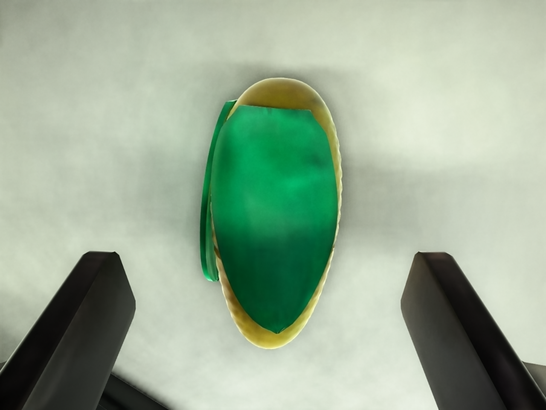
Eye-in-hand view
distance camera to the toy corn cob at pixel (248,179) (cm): 7.5
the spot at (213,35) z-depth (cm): 10.6
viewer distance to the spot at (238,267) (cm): 8.2
